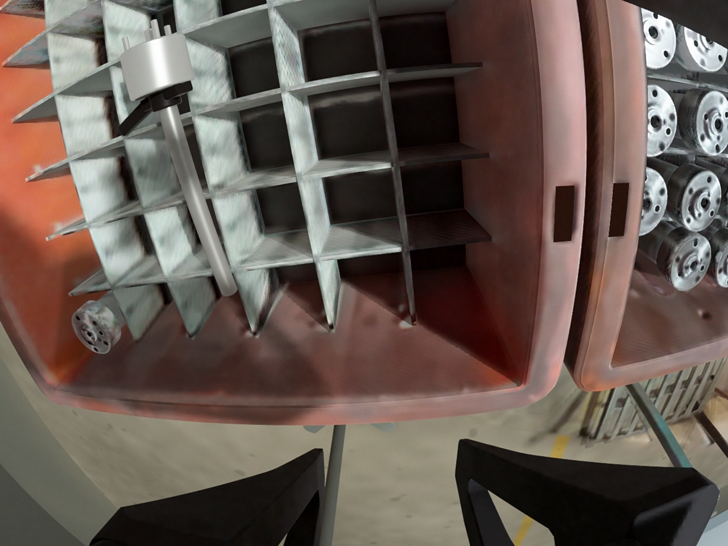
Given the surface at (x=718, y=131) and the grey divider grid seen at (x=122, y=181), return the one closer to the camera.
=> The surface at (x=718, y=131) is the nearer one.
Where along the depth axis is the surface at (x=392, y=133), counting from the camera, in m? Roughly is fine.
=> Estimated at 0.16 meters.
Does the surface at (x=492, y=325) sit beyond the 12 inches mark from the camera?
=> nope
